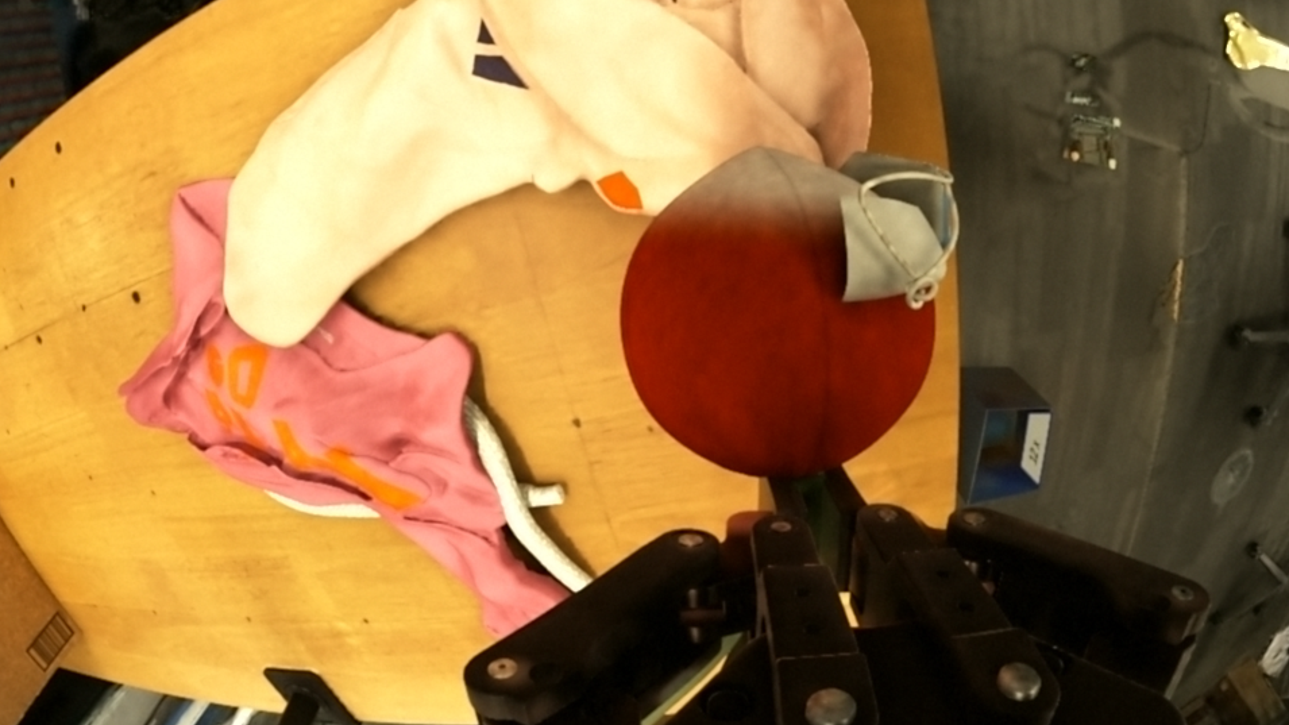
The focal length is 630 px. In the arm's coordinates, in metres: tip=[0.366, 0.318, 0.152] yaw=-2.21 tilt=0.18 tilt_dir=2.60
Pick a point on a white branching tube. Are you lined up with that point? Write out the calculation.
White branching tube: pixel (533, 538)
Going straight down, the gripper lands at: (734, 293)
Gap right in the picture ≈ -0.119 m
Gap up in the picture ≈ -0.140 m
Picture right, in the arm's axes = (cos(yaw), sin(yaw)) = (cos(-2.21), sin(-2.21)) = (-0.597, -0.803)
Picture up, in the arm's axes = (-sin(yaw), cos(yaw)) = (0.803, -0.597)
Move = gap right × picture right + gap up × picture up = -0.119 × (-0.597, -0.803) + (-0.140) × (0.803, -0.597) = (-0.041, 0.179) m
Goal = tip + move = (0.366, 0.318) + (-0.041, 0.179) = (0.325, 0.497) m
Length of the move = √((-0.041)² + 0.179²) = 0.184 m
Lined up (within 0.02 m)? 0.184 ≥ 0.02, so no
